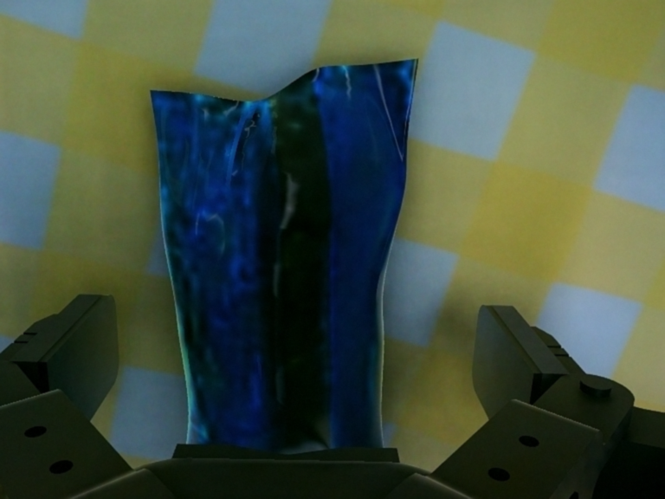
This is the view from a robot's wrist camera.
The left-right offset of the point at x=654, y=123 with respect to the end effector is 3.6 inches right.
The left-right offset of the point at x=428, y=384 with respect to the end effector is 1.4 inches right.
The left-right offset of the point at x=631, y=209 with respect to the end effector is 3.5 inches right.
Seen from the wrist camera, the point at x=631, y=209 sits off the gripper axis vertically, at 1.0 inches up.
